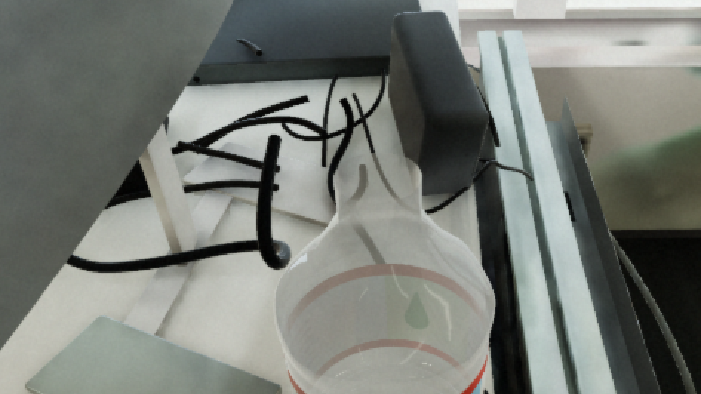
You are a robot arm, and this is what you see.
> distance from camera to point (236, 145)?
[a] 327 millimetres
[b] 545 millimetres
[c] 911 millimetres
b
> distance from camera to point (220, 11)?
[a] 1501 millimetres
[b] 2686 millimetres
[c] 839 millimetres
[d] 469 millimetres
d
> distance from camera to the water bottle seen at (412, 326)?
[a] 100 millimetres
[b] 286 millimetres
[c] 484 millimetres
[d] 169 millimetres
d
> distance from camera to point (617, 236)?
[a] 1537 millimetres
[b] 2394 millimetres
a
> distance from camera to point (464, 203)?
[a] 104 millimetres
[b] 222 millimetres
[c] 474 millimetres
c
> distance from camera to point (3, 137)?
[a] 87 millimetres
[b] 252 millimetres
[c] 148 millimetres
b
